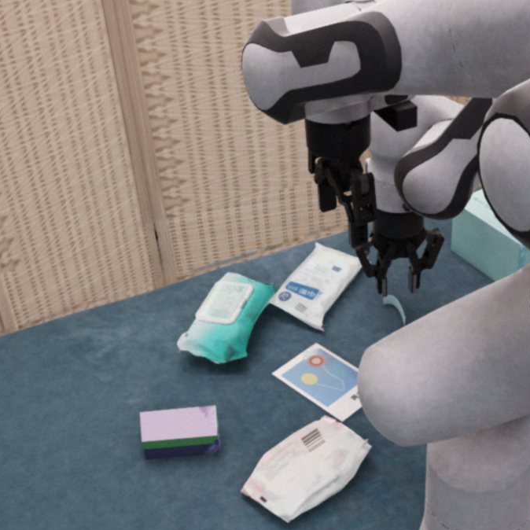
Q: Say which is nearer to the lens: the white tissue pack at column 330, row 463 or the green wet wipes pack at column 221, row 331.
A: white tissue pack
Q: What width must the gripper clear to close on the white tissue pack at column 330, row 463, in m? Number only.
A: 0.10
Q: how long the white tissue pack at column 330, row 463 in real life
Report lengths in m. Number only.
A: 0.17
